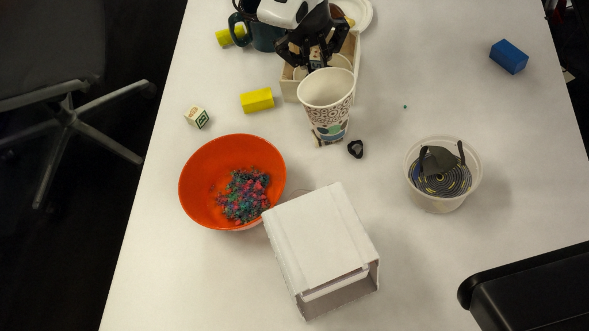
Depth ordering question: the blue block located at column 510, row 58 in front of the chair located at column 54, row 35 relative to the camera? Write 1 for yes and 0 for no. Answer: 1
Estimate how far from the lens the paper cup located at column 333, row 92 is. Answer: Approx. 81.9 cm
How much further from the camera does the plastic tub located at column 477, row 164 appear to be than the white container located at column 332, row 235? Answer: Approx. 10.7 cm
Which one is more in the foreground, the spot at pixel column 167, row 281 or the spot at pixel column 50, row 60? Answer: The spot at pixel column 167, row 281
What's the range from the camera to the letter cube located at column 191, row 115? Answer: Approx. 87.7 cm
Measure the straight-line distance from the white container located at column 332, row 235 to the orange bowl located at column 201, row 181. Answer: Approx. 29.8 cm
